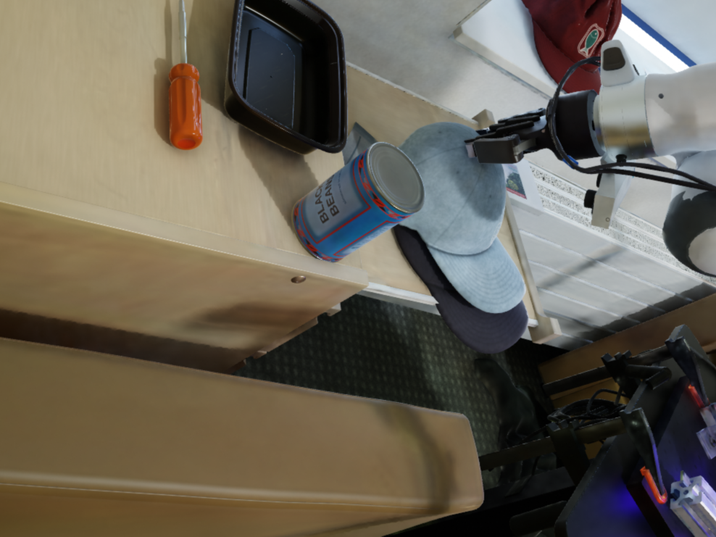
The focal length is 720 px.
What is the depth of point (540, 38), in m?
1.264
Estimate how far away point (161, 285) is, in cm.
67.2
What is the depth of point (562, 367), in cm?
197.1
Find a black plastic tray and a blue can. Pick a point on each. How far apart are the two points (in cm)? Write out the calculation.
Black plastic tray: at (303, 87), depth: about 83.9 cm
Blue can: at (377, 182), depth: about 64.5 cm
Offset in the image plane: about 13.6 cm
Depth offset = 83.9 - 64.5 = 19.4 cm
Total distance = sqrt(offset in the image plane^2 + depth offset^2) = sqrt(13.6^2 + 19.4^2) = 23.7 cm
